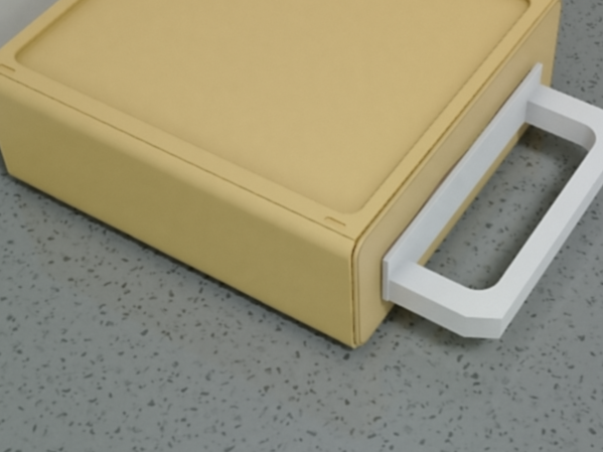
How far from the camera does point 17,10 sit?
2.152 feet

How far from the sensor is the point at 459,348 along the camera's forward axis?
575mm

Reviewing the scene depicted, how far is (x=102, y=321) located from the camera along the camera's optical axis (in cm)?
59.6

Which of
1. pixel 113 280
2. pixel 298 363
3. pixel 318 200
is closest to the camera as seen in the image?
pixel 318 200

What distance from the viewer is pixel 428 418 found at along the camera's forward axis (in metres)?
0.55

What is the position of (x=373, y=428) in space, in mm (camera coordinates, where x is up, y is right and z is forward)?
(-89, 32, 549)

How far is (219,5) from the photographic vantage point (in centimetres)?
62.4

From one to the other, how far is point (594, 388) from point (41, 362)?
0.825 feet

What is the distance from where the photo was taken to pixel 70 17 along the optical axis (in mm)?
623

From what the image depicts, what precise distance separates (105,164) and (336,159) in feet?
0.36

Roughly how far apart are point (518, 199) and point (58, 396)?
0.24 meters

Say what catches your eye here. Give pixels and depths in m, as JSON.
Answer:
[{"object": "yellow drawer", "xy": [369, 141], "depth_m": 0.558}]

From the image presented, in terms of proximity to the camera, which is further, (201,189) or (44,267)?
(44,267)

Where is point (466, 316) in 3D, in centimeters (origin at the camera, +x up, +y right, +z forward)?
(-3.9, 7.1, 53.6)

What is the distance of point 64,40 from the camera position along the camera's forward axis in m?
0.61

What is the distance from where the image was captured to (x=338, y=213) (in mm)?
527

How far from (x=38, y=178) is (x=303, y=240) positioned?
16.9 centimetres

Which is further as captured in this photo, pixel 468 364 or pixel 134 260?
pixel 134 260
